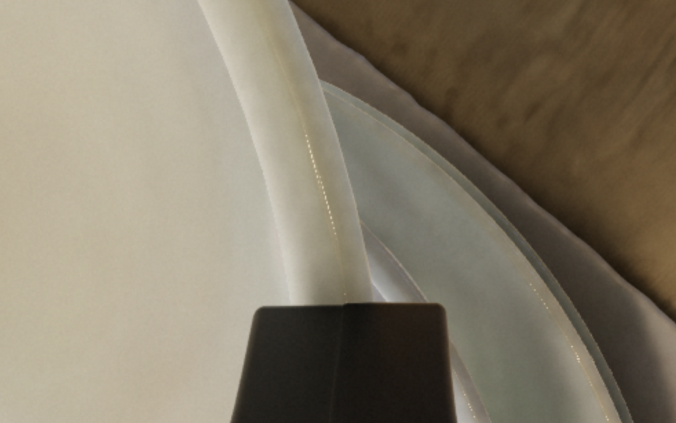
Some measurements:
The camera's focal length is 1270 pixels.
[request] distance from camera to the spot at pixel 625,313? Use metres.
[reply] around 0.206 metres
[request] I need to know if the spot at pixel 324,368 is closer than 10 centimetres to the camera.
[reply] yes
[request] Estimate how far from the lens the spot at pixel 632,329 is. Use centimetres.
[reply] around 20.6 centimetres
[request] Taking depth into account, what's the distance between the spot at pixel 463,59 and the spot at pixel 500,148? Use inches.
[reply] around 0.6 inches
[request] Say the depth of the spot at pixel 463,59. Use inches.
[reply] around 8.3 inches
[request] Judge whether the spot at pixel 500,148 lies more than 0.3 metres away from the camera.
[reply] no
